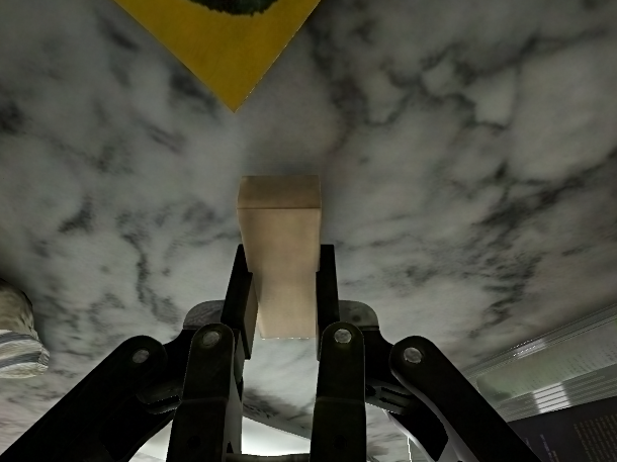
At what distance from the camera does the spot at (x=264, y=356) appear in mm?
242 millimeters.
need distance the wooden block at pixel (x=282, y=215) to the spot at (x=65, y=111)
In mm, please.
76 millimeters.
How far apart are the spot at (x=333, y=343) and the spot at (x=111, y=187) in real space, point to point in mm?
99 millimeters.
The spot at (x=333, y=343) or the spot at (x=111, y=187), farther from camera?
The spot at (x=111, y=187).
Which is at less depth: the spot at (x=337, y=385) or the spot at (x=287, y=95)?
The spot at (x=337, y=385).
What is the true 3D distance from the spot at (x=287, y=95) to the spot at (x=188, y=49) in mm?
39 millimeters.
